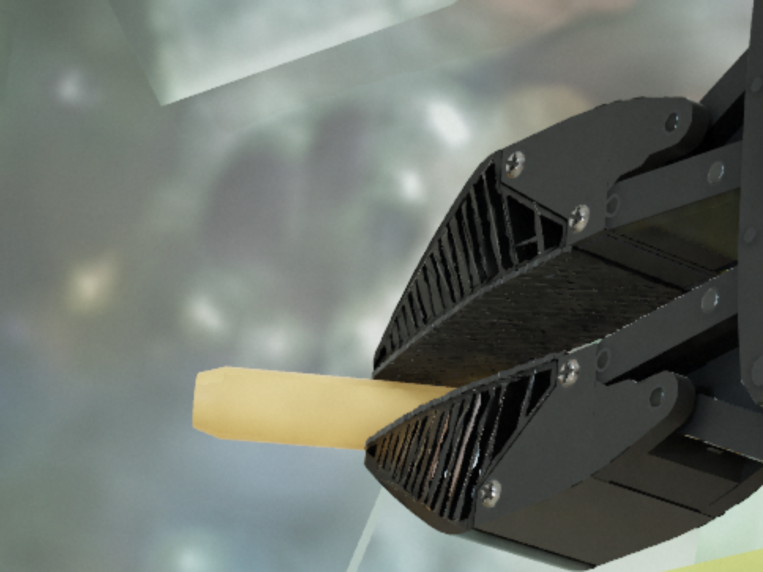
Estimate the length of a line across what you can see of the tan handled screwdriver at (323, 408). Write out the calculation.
True size ≈ 1.3 cm
Edge pixels: (320, 447), (326, 375)
Size in the image = √((326 − 320)² + (447 − 375)²) = 72 px
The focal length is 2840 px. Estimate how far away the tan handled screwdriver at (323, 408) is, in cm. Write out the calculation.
Depth = focal length × true size / size in the image = 2840 × 1.3 / 72 = 51.3 cm
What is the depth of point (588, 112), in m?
0.47
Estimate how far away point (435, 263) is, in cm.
49.7
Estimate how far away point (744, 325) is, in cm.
39.7
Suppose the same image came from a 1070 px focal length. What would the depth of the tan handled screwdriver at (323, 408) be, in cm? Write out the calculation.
Depth = focal length × true size / size in the image = 1070 × 1.3 / 72 = 19.3 cm
